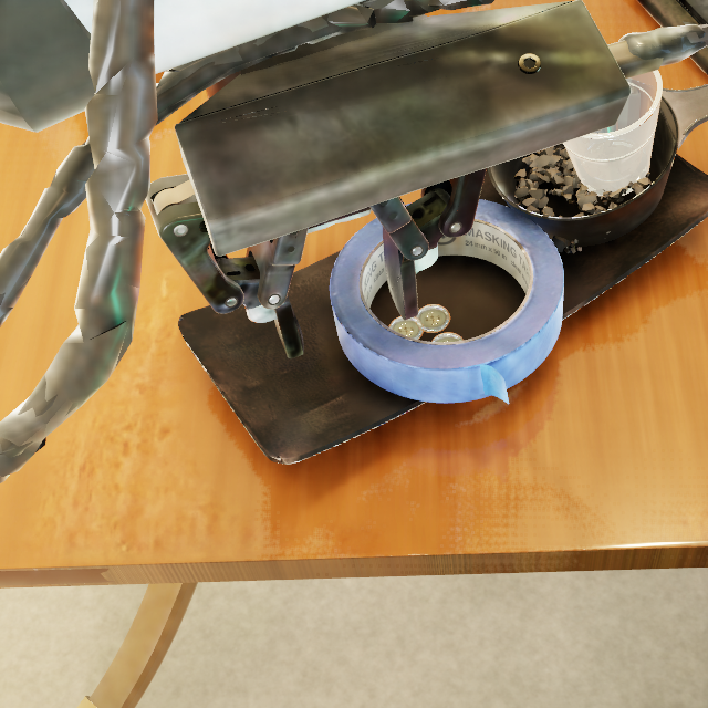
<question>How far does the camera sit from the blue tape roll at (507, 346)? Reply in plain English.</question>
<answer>Roughly 50.5 centimeters from the viewpoint.</answer>
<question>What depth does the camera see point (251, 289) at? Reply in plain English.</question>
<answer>Close to 48.3 centimeters.</answer>
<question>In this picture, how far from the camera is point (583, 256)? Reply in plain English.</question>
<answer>Approximately 57.1 centimeters.</answer>
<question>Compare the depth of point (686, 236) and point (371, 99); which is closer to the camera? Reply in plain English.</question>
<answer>Point (371, 99) is nearer.</answer>
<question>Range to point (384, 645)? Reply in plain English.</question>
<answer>Roughly 128.2 centimeters.</answer>
